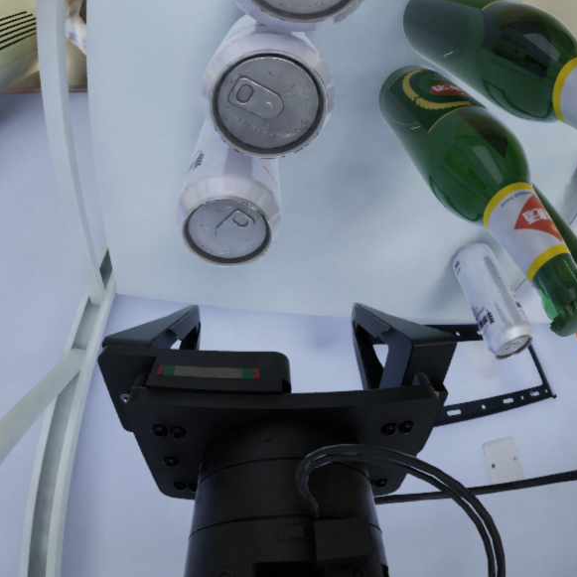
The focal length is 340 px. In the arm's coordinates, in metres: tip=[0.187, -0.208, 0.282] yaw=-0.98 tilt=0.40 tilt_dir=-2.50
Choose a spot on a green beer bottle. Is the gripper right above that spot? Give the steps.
Green beer bottle: at (460, 144)
Going straight down, the gripper lands at: (269, 150)
Gap right in the image: about 0.110 m
Gap up in the image: about 0.087 m
Image right, in the arm's axes = (cos(yaw), sin(yaw)) = (cos(-0.98), sin(-0.98)) = (0.557, -0.830)
Image up, in the arm's axes = (-sin(yaw), cos(yaw)) = (0.830, 0.557)
Move = gap right * image right + gap up * image up = 0.110 * (0.557, -0.830) + 0.087 * (0.830, 0.557) = (0.133, -0.043) m
Target = tip + move = (0.187, -0.208) + (0.133, -0.043) = (0.320, -0.251) m
Length of the move = sqrt(0.133^2 + (-0.043)^2) = 0.140 m
Lined up (within 0.02 m)? 0.140 >= 0.02, so no
